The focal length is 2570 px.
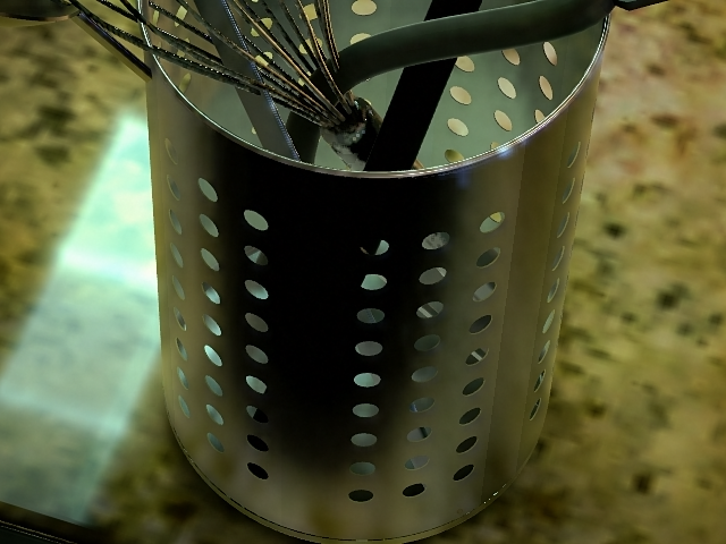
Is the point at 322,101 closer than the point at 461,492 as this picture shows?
Yes

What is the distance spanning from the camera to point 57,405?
793mm

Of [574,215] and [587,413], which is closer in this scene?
[574,215]

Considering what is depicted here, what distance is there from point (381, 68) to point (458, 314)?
0.231ft

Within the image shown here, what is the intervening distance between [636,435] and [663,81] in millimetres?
145

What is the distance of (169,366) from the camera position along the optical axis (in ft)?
2.492

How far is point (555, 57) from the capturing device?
0.885m

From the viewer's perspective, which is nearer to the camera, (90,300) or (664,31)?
(90,300)

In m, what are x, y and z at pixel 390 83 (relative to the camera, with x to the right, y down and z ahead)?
(0.008, -0.057, 0.780)

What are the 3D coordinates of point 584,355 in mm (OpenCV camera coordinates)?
(70, 26, 812)

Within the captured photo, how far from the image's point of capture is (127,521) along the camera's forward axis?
77.0 cm

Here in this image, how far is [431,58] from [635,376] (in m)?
0.170

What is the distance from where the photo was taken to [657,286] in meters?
0.829

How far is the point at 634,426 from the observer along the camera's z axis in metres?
0.797

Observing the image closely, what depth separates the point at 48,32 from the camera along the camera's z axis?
883mm

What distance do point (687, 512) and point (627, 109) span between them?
6.25 inches

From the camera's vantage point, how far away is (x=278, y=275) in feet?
2.181
